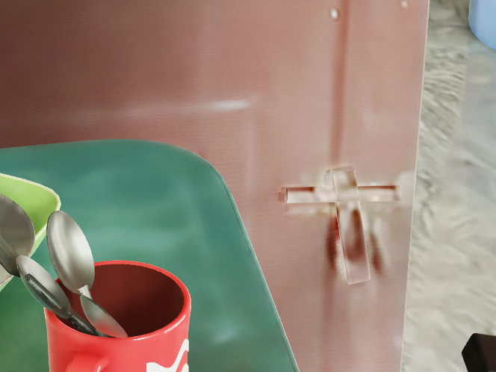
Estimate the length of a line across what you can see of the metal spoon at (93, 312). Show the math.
Physical span ≈ 3.3 cm
Endpoints: (79, 298), (118, 337)
Span in the image = √((118 - 79)² + (337 - 298)²) = 55 px
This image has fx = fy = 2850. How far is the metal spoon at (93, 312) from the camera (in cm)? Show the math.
Distance from the camera = focal length × physical span / span in the image = 2850 × 3.3 / 55 = 171.0 cm
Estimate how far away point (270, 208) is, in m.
2.492
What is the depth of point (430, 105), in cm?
341.6
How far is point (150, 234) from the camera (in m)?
1.912
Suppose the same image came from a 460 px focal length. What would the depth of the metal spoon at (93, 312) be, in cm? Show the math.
Distance from the camera = focal length × physical span / span in the image = 460 × 3.3 / 55 = 27.6 cm
